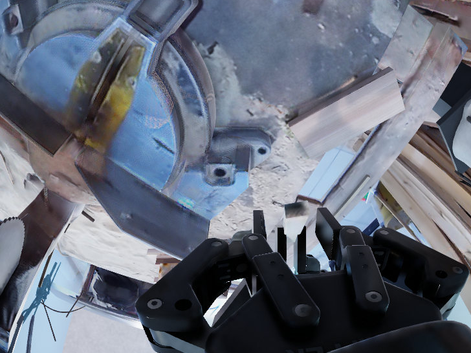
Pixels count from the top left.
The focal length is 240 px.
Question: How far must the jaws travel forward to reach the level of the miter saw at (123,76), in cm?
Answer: About 7.1 cm, forward only.

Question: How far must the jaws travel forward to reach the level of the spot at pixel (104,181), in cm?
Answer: About 9.3 cm, forward only.

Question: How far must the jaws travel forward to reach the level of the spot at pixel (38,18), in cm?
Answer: About 5.0 cm, forward only.

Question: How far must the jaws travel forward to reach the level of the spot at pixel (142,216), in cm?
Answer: About 10.1 cm, forward only.

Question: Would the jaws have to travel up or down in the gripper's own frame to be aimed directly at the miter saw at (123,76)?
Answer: Go up.

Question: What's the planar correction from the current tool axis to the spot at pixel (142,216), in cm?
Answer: It's 16.3 cm left and 4.6 cm down in the gripper's frame.

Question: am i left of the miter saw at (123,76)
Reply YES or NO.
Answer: NO

